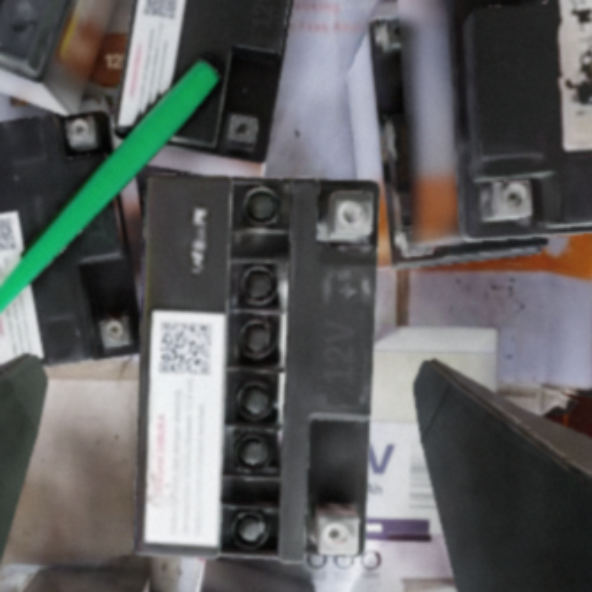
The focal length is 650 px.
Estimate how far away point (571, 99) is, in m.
0.20
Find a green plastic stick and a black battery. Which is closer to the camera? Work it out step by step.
Green plastic stick: at (68, 218), depth ≈ 28.4 cm
Black battery: at (239, 474), depth ≈ 18.9 cm
Comparison: 18.9 < 28.4
Closer to the camera: black battery
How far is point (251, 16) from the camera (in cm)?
28.5
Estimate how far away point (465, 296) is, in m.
0.38
